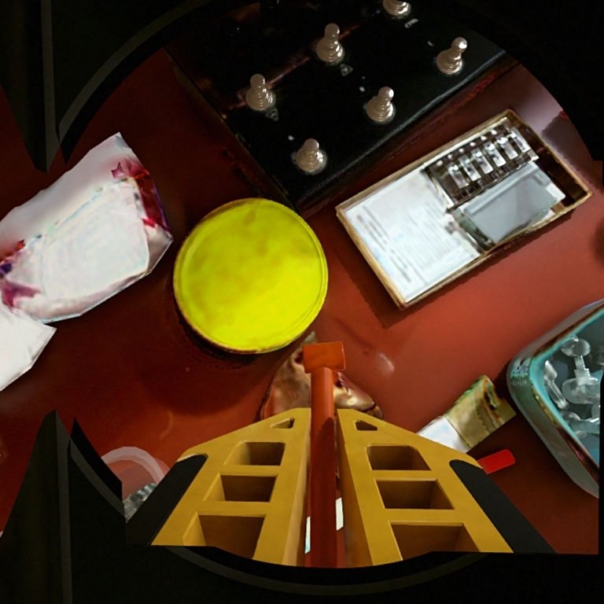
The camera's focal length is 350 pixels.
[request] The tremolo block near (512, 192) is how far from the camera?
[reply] 9.4 inches
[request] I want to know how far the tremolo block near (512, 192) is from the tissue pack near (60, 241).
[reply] 11.8 inches
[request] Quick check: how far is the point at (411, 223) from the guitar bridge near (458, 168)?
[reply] 2.0 inches
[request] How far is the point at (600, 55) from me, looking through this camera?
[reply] 0.5 inches
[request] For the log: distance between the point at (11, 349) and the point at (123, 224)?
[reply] 4.4 inches
